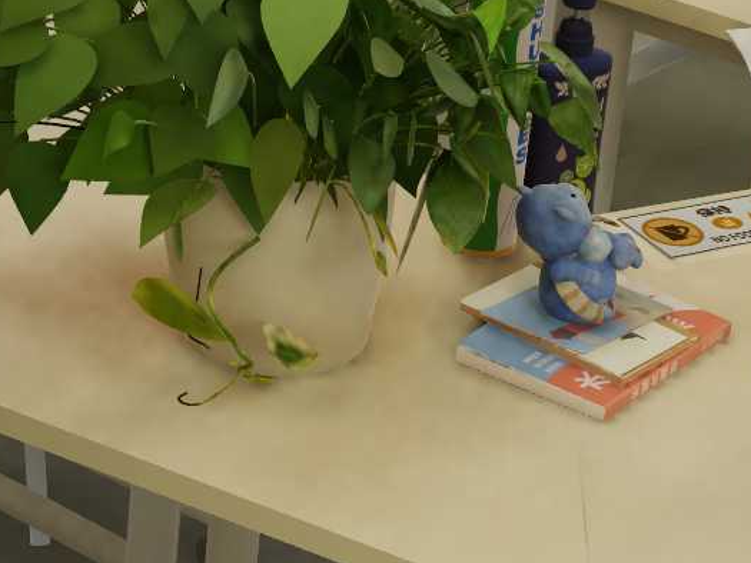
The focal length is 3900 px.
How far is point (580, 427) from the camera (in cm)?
321.8
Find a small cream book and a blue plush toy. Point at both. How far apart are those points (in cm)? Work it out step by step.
Small cream book: at (612, 355), depth ≈ 328.5 cm
Blue plush toy: at (570, 265), depth ≈ 328.1 cm
Offset across the image ≈ 8.4 cm
Depth offset = 328.5 - 328.1 = 0.4 cm
Total distance = √(offset across the image² + depth offset²) = √(8.4² + 0.4²) = 8.4 cm
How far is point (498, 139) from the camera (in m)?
3.181
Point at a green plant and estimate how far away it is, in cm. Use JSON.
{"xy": [276, 132], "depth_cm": 309.7}
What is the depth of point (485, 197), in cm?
312.4
